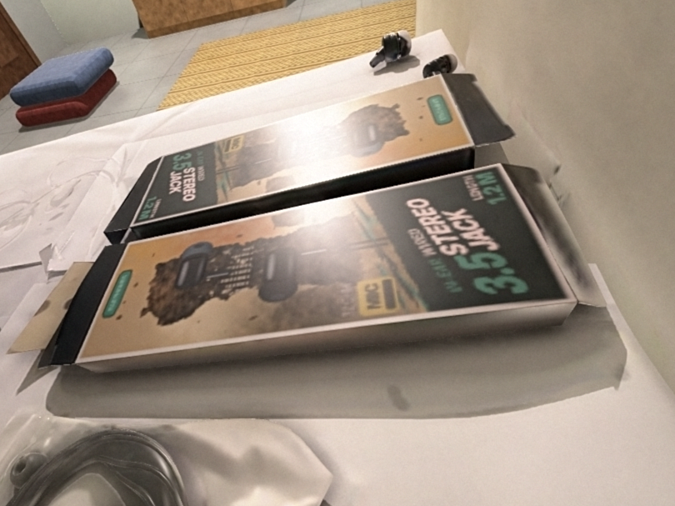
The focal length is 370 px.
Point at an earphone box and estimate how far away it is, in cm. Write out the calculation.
Pixel: (227, 285)
Endpoints: (48, 295), (575, 239)
Span in pixels = √((575 - 48)² + (295 - 239)²) = 530 px
Real span ≈ 23.7 cm
Depth = focal length · real span / span in pixels = 370 · 23.7 / 530 = 16.5 cm
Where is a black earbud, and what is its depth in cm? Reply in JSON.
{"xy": [387, 53], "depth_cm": 27.2}
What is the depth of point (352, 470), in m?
0.11
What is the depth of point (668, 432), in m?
0.09
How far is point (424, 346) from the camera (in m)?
0.13
